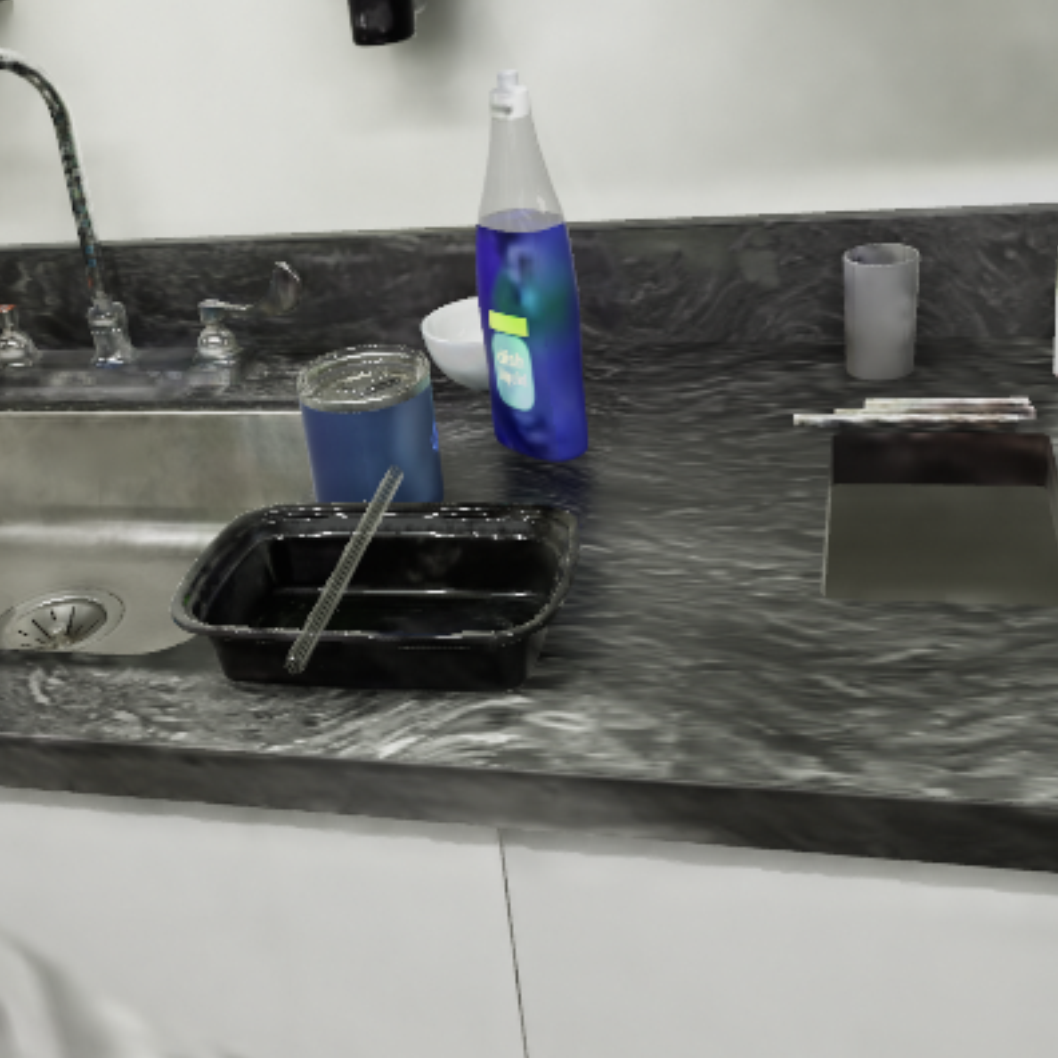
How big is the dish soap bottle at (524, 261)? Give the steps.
Physical size ≈ 27.1 cm
Edge pixels: (507, 69), (543, 458)
Size in the image = √((543 - 507)² + (458 - 69)²) = 391 px
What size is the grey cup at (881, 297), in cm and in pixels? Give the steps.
Physical size ≈ 10.6 cm
Edge pixels: (881, 243), (881, 381)
Size in the image = 381 - 243 = 138 px
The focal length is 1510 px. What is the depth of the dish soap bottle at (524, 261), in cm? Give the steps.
Distance = focal length × physical size / size in the image = 1510 × 27.1 / 391 = 104.7 cm
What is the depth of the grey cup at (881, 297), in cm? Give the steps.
Distance = focal length × physical size / size in the image = 1510 × 10.6 / 138 = 116.0 cm
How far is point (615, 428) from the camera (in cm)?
112.8
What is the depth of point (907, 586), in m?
1.250
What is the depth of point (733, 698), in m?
0.798
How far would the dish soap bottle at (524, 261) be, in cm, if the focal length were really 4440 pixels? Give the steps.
Distance = focal length × physical size / size in the image = 4440 × 27.1 / 391 = 307.7 cm
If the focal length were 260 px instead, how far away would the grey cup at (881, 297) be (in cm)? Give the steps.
Distance = focal length × physical size / size in the image = 260 × 10.6 / 138 = 20.0 cm
